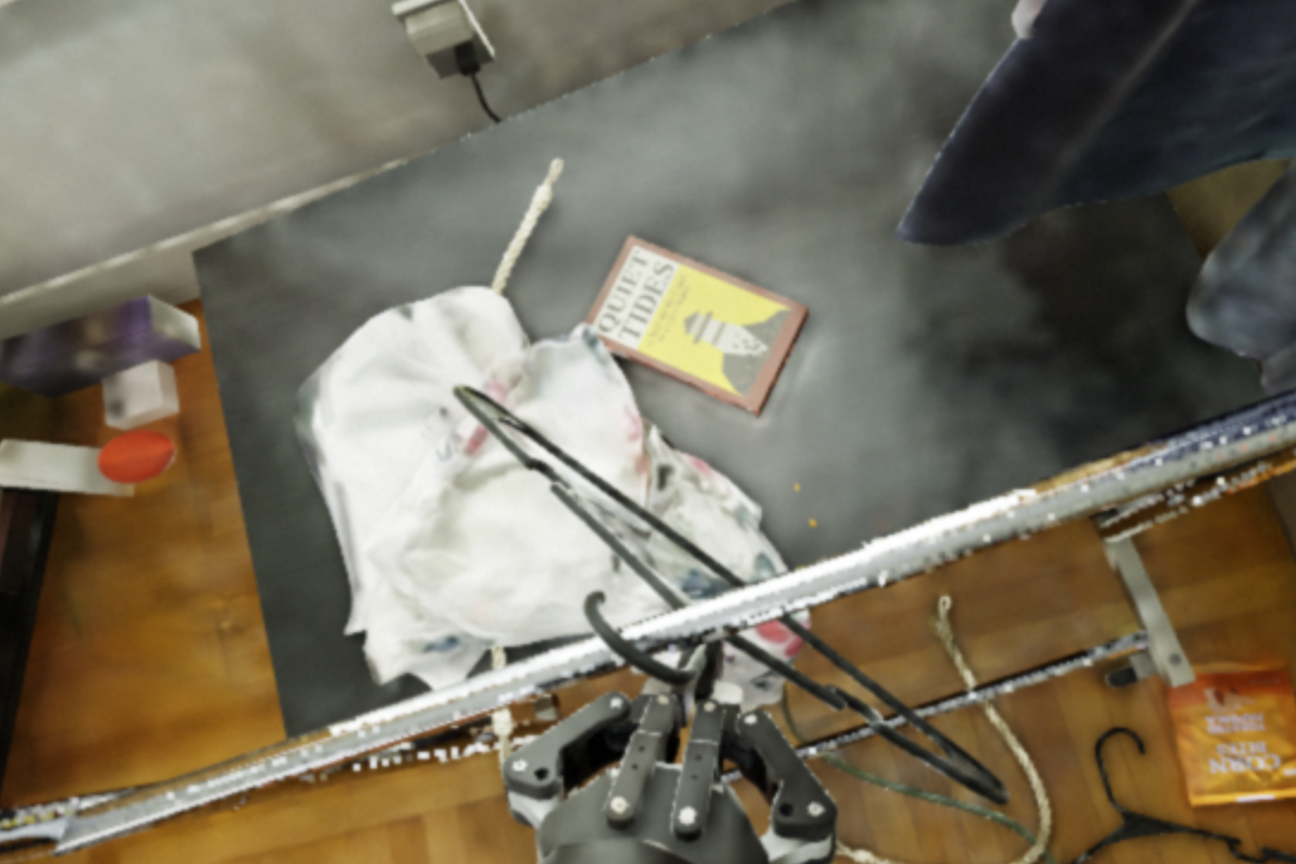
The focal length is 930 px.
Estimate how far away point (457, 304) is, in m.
0.879
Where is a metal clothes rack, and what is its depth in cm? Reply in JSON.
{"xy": [1237, 437], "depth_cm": 36.0}
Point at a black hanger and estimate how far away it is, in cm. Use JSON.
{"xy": [485, 416], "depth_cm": 56.9}
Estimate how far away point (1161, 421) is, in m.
0.768
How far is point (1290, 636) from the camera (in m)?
1.117
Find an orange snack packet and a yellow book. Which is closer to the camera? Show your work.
Orange snack packet: at (1225, 712), depth ≈ 108.8 cm
Yellow book: at (702, 323), depth ≈ 84.3 cm
Comparison: 84.3 < 108.8
Closer: yellow book
